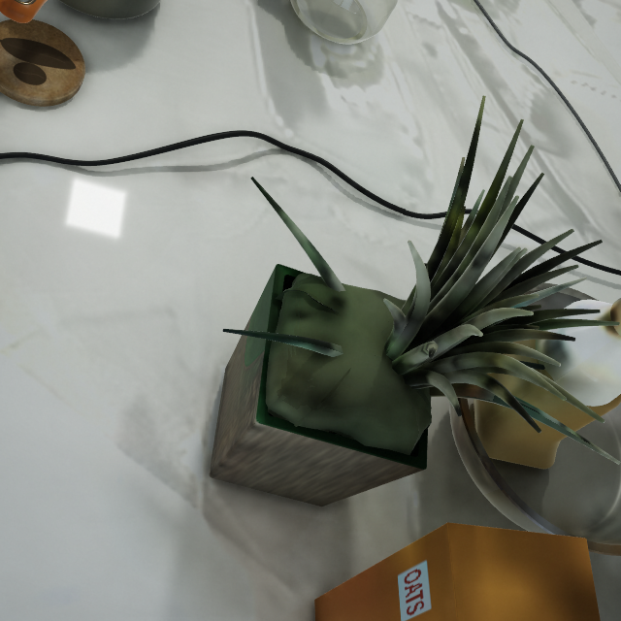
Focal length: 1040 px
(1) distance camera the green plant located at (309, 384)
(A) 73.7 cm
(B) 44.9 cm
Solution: A
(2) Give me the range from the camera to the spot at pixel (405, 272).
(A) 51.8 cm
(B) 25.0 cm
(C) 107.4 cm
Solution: C
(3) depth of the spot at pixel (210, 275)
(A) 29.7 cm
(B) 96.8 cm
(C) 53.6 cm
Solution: B
